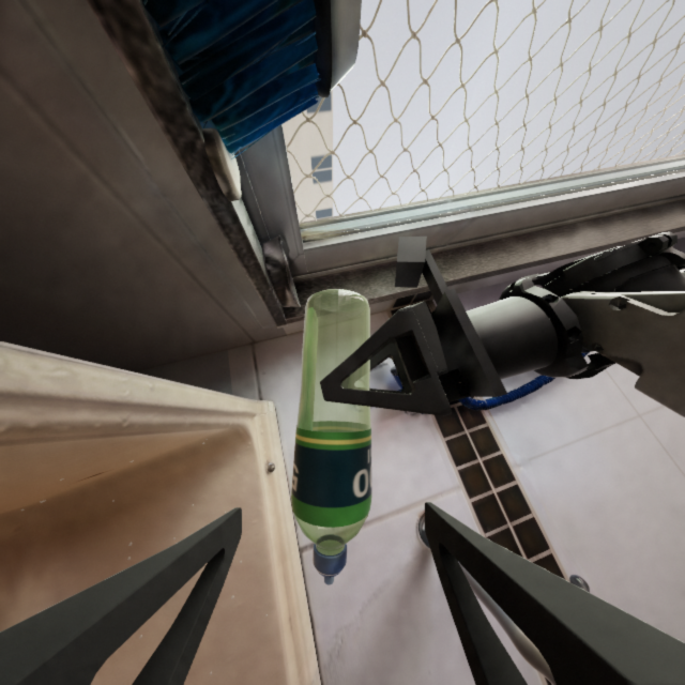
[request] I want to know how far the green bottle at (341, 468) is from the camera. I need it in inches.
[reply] 5.4 in
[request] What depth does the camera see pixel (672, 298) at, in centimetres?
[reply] 10.4 cm
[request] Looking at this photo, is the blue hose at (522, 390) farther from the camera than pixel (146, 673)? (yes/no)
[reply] yes
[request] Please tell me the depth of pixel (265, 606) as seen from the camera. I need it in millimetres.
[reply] 249 mm
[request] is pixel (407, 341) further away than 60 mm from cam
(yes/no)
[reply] yes
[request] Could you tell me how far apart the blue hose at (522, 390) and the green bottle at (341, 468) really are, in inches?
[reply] 16.7 in
